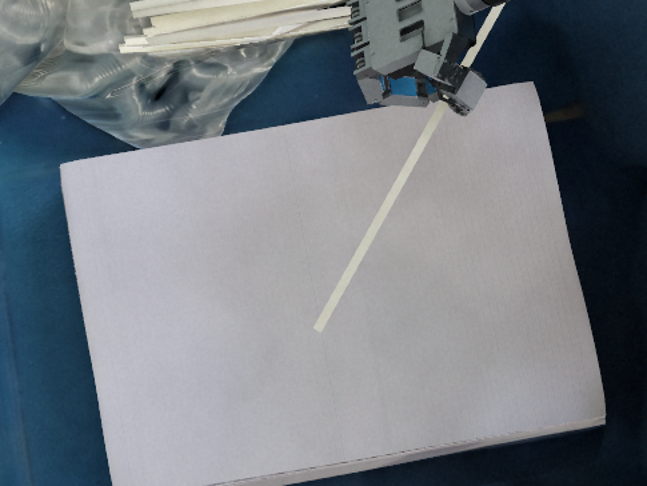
| the long thin strip located at 320,326 depth from viewpoint | 3.31 m |
| lens-to-point 240,366 distance | 3.44 m |
| point 494,234 distance to camera | 3.48 m |
| camera depth of point 374,302 | 3.46 m |
| depth of point 466,132 | 3.51 m |
| camera-to-point 412,180 distance | 3.50 m |
| point 32,371 depth value | 3.54 m |
